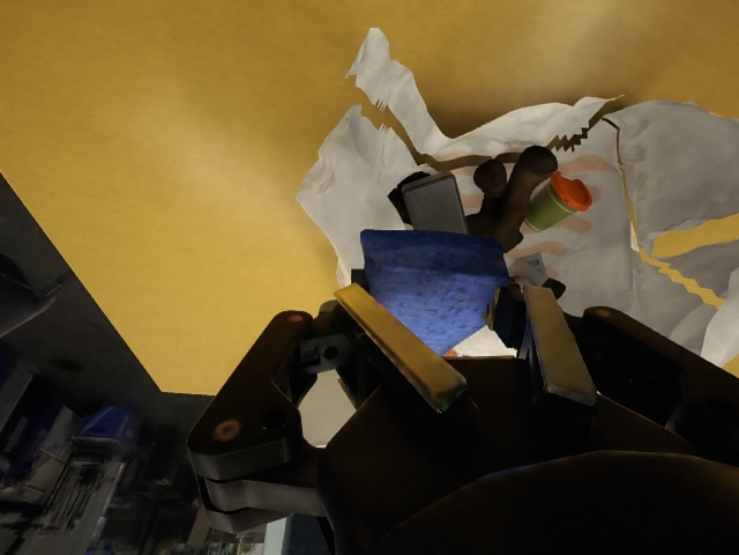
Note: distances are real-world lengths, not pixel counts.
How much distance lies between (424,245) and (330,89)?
23.0 cm

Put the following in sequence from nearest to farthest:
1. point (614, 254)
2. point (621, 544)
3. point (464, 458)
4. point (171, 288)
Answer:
point (621, 544), point (464, 458), point (614, 254), point (171, 288)

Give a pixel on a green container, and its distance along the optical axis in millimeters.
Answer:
(547,213), 356 millimeters

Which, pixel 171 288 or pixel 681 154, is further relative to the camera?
pixel 171 288

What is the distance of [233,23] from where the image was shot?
0.269 meters

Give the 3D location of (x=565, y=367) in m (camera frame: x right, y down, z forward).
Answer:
(0.047, 0.021, 0.081)

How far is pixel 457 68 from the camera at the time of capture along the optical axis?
293mm

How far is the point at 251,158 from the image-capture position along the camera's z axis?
35.8 cm

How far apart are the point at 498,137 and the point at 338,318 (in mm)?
259

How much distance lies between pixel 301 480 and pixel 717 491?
66mm

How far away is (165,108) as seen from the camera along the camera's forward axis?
31.9cm

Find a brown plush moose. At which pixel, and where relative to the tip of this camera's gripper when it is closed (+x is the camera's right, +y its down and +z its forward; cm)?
(507,213), offset (11.5, -6.9, 17.4)

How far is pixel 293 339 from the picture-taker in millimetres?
105

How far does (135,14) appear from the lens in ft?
0.869

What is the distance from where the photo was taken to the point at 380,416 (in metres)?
0.080

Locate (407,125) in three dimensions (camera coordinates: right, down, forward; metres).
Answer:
(0.030, -0.120, 0.268)

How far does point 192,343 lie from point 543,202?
63.6 centimetres

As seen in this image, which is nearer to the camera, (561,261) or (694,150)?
(694,150)

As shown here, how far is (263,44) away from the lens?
0.918 ft
